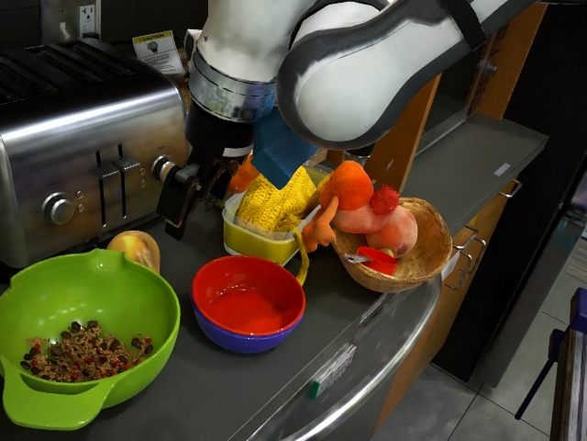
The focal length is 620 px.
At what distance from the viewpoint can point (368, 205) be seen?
0.896 metres

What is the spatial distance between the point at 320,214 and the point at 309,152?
0.309 m

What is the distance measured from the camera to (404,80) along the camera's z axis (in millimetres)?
452

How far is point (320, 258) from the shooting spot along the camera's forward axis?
3.071 ft

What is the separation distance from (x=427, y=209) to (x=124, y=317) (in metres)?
0.500

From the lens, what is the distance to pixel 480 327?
73.89 inches

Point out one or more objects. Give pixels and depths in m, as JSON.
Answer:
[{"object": "red bowl", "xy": [272, 300], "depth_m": 0.813}, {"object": "green bowl", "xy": [152, 307], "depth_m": 0.711}]

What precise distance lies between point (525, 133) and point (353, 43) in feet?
3.991

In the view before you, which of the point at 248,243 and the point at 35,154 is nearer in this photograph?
the point at 35,154

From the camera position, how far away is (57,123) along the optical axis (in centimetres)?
72.6

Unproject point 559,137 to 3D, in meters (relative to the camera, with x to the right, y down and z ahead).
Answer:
(0.665, -0.207, 1.545)

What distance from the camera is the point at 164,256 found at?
0.870 m

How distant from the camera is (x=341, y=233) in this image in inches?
36.71

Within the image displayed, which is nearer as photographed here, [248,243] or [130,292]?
[130,292]

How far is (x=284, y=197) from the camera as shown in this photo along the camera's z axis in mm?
932

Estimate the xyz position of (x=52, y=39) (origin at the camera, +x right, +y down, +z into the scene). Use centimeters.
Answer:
(-37.3, -27.9, 96.0)

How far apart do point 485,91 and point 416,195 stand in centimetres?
56.0

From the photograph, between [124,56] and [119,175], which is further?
[124,56]
